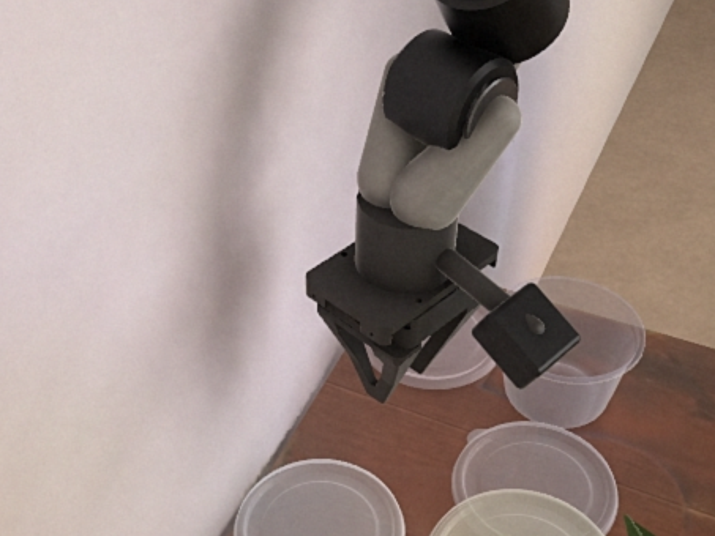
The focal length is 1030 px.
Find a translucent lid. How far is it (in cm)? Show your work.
Position in the image: (297, 522)
Edge pixels: (233, 532), (405, 532)
Size in pixels = 405 − 233 = 172 px
True size ≈ 12.0 cm
Distance from the camera = focal length × true size / size in pixels = 1030 × 12.0 / 172 = 71.9 cm
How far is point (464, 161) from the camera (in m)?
0.53
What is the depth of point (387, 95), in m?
0.54
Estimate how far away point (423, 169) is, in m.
0.53
